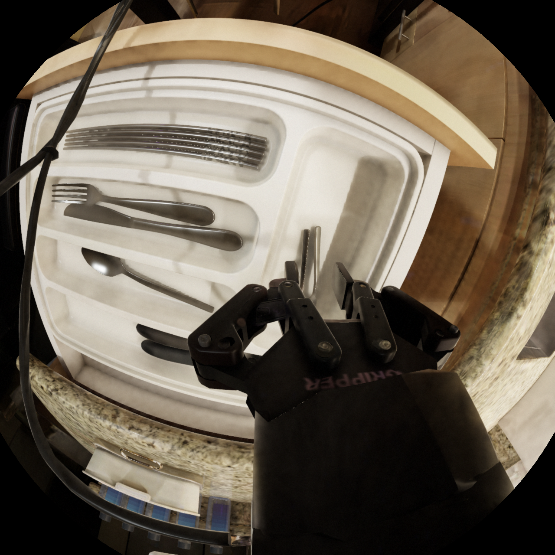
Q1. How far must I translate sideways so my jaws align with the steel chopstick located at column 107, row 137 (centimeters)?
A1. Left by 18.8cm.

Q2. Gripper-frame vertical error to the steel chopstick located at column 107, row 137 (centimeters)?
A2. Up by 13.3cm.

Q3. How far from the tips of my gripper is the fork located at column 181, row 214 (centimeters)?
A3. Approximately 12.1cm.

Q4. Find how much the table knife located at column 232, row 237 is above or below the end effector axis, per the wrist camera. Measure in centimeters.
A4. Up by 2.4cm.

Q5. The table knife on the left side of the tool? Answer yes or no.
A5. Yes.

Q6. What two moves in the plane normal to the approach direction would put the TCP in line with the surface at column 379, row 171 (centimeters)?
A6. Right by 5.8cm, then up by 8.5cm.

Q7. Along the tool's pointing axis, how far past the tip is the surface at column 224, row 203 (centimeters)?
A7. Approximately 2.3cm.

Q8. What's the fingertip-to-target distance if the target is the surface at column 470, row 169 (centimeters)?
A8. Approximately 28.6cm.

